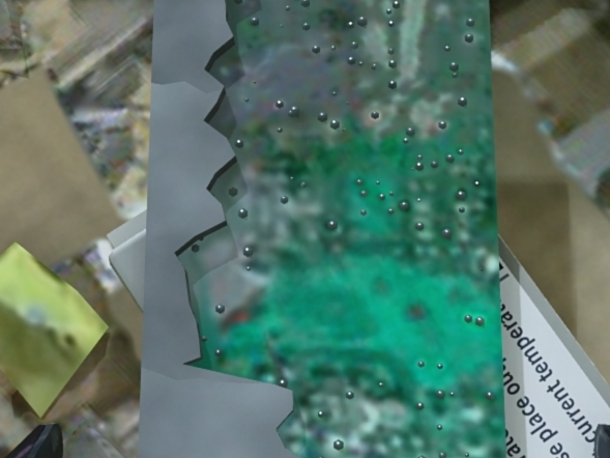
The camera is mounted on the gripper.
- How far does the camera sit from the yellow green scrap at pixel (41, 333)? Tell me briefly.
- Somewhere near 8.1 inches.
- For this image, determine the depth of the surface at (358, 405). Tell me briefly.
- Around 6.6 inches.
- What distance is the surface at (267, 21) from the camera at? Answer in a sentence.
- The surface at (267, 21) sits about 7.3 inches away.
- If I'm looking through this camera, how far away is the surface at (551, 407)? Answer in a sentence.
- The surface at (551, 407) sits about 6.9 inches away.
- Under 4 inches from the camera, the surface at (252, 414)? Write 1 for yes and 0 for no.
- 0
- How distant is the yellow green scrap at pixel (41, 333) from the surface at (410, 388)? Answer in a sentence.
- It comes to 3.2 inches.
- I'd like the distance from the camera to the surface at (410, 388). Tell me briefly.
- Maybe 6.6 inches.
